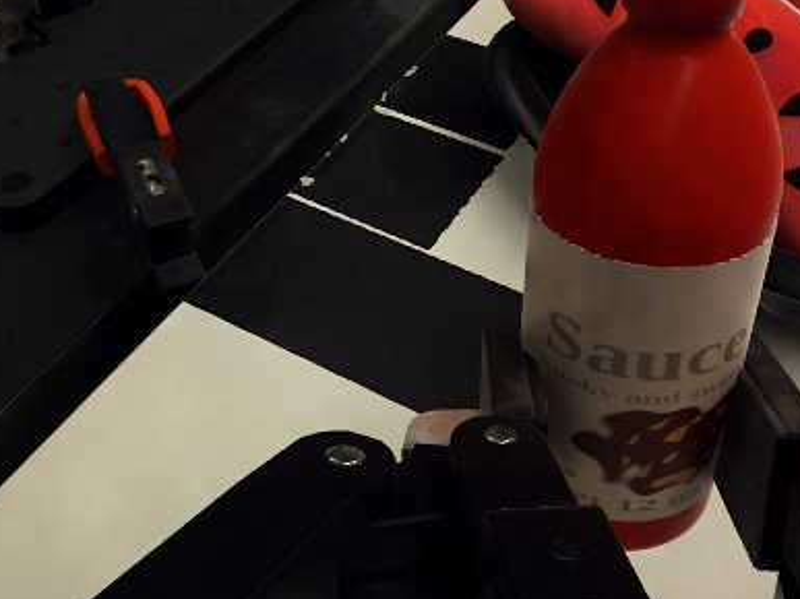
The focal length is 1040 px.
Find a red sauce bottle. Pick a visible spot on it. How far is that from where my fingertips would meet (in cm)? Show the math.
Where the fingertips would meet: pixel (617, 367), depth ≈ 17.1 cm
Red sauce bottle: pixel (612, 222), depth ≈ 13.0 cm
Forward = object depth − fingertip depth = 13.0 − 17.1 = -4.1 cm
Right of the fingertips ≈ -0.9 cm
Down from the fingertips ≈ -2.1 cm
Straight-line distance = √(forward² + right² + down²) = √((-4.1)² + (-0.9)² + (-2.1)²) = 4.7 cm
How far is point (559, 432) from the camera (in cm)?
15.4
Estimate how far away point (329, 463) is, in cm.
12.0
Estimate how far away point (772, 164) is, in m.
0.131
